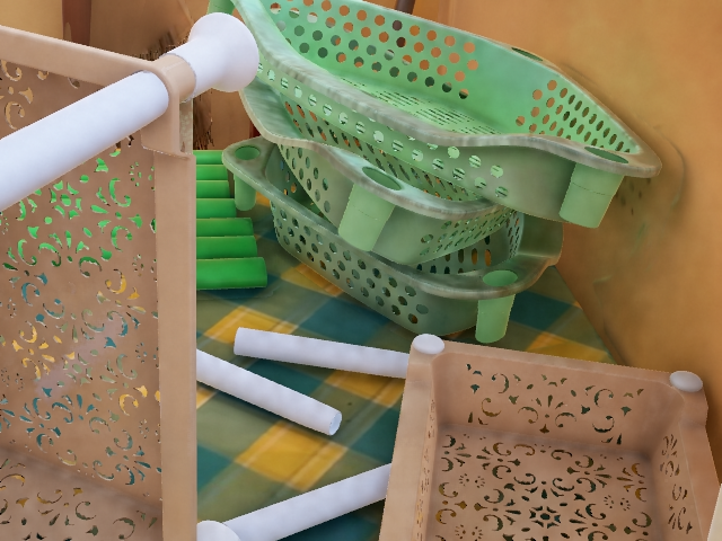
Depth reading at the beige basket rack near (x=65, y=143) (inches)?
Answer: 13
Depth reading at the green corner basket near (x=511, y=79) (inches)?
Answer: 35
Depth reading at the spot at pixel (x=165, y=211) (inches)?
Answer: 16
Depth reading at the spot at pixel (x=229, y=401) (inches)?
Answer: 27
Depth reading at the spot at pixel (x=305, y=433) (inches)?
Answer: 26
Depth reading at the spot at pixel (x=687, y=500) (inches)?
Answer: 23
